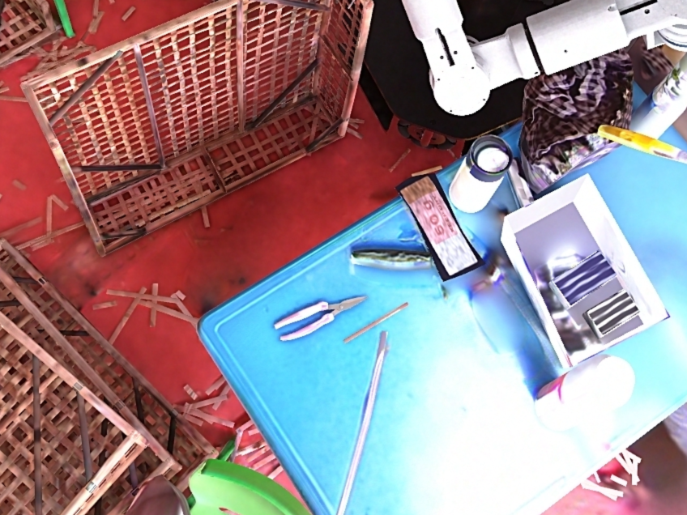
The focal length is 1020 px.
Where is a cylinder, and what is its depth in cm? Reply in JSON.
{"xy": [577, 386], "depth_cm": 157.5}
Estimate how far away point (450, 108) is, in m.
1.522
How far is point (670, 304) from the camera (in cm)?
190.8
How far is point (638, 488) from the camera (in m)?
2.253
